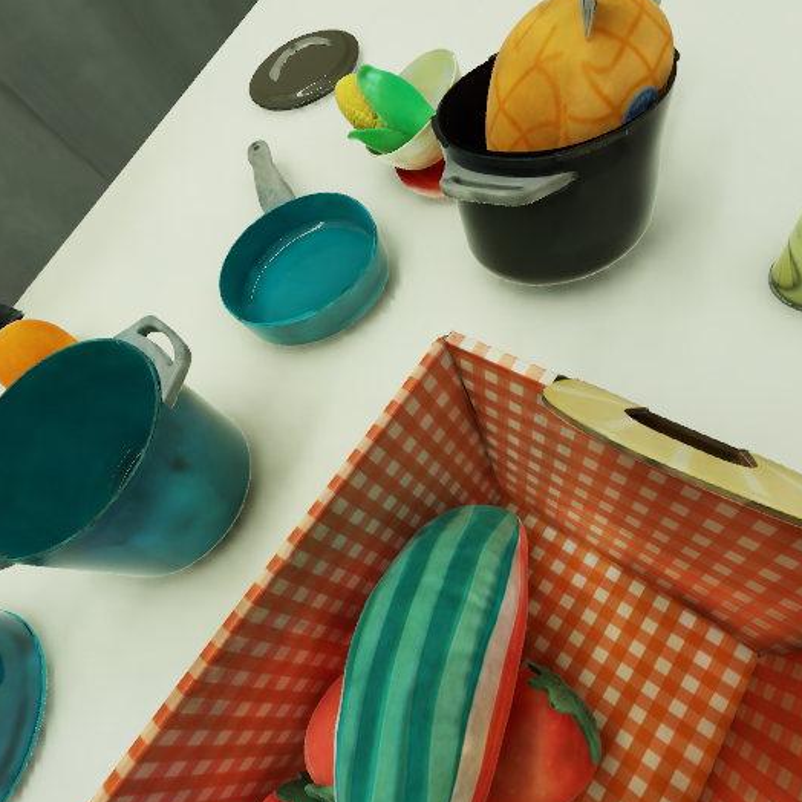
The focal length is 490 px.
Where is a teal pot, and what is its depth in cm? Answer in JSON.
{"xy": [147, 504], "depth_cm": 22.0}
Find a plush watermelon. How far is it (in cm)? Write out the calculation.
Location: (452, 626)
Endpoints: (341, 691), (506, 724)
Span in the image = sqrt((506 - 341)**2 + (724 - 691)**2) = 168 px
True span ~ 5.0 cm
Depth = focal length * true span / span in the image = 490 * 5.0 / 168 = 14.6 cm
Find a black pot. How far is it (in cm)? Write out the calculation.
Location: (579, 204)
Endpoints: (444, 171), (659, 164)
Span in the image = sqrt((659 - 444)**2 + (171 - 164)**2) = 215 px
True span ~ 10.3 cm
Depth = focal length * true span / span in the image = 490 * 10.3 / 215 = 23.5 cm
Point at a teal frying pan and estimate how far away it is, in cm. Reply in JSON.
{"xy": [343, 264], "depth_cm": 34.3}
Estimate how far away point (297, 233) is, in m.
0.366
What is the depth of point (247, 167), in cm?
42.5
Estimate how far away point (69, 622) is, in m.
0.284
